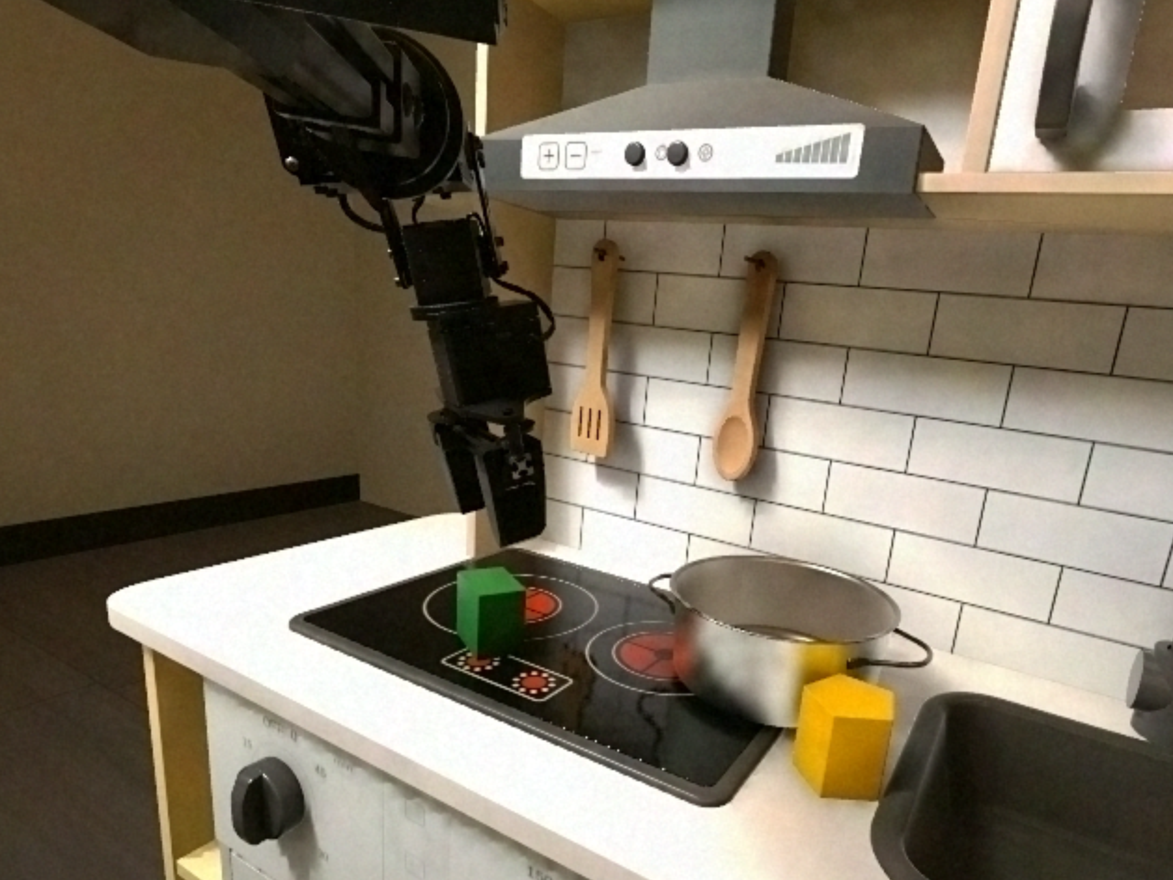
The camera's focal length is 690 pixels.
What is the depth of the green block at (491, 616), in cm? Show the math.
Physical span ~ 5.0 cm
Opposite edges: (491, 569), (491, 658)
Span in pixels = 658 - 569 = 89 px
Depth = focal length * physical span / span in pixels = 690 * 5.0 / 89 = 38.8 cm
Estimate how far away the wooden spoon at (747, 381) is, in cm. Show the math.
Physical span ~ 15.0 cm
Opposite edges: (728, 480), (773, 253)
Span in pixels = sqrt((773 - 728)**2 + (480 - 253)**2) = 231 px
Depth = focal length * physical span / span in pixels = 690 * 15.0 / 231 = 44.8 cm
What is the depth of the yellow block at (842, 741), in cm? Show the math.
Physical span ~ 5.0 cm
Opposite edges: (833, 797), (852, 679)
Span in pixels = sqrt((852 - 833)**2 + (797 - 679)**2) = 120 px
Depth = focal length * physical span / span in pixels = 690 * 5.0 / 120 = 28.8 cm
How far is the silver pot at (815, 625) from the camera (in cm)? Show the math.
Physical span ~ 12.4 cm
Opposite edges: (677, 671), (882, 589)
Span in pixels = sqrt((882 - 677)**2 + (671 - 589)**2) = 221 px
Depth = focal length * physical span / span in pixels = 690 * 12.4 / 221 = 38.7 cm
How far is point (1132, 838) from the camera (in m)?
0.348
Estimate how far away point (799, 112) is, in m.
0.343
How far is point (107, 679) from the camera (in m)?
1.298
